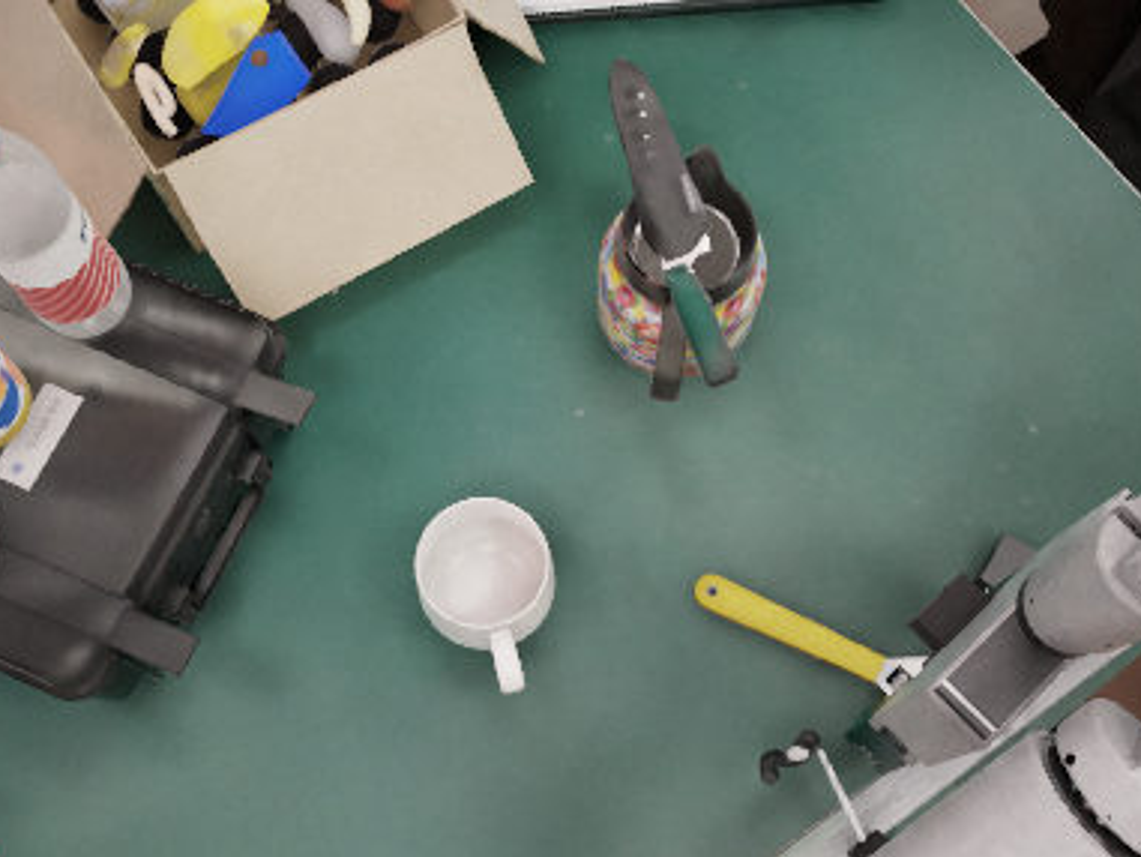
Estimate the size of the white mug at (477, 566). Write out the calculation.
Real size ≈ 9.7 cm
Endpoints: (432, 521), (537, 625)
Apparent size = √((537 − 432)² + (625 − 521)²) = 148 px
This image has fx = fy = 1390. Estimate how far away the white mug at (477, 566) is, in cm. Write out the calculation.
Distance = focal length × real size ÷ apparent size = 1390 × 9.7 ÷ 148 = 91.1 cm
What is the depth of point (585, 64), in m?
1.12
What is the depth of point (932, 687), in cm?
68.1
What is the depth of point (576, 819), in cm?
93.4
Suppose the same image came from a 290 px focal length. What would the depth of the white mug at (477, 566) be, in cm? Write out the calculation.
Distance = focal length × real size ÷ apparent size = 290 × 9.7 ÷ 148 = 19.0 cm
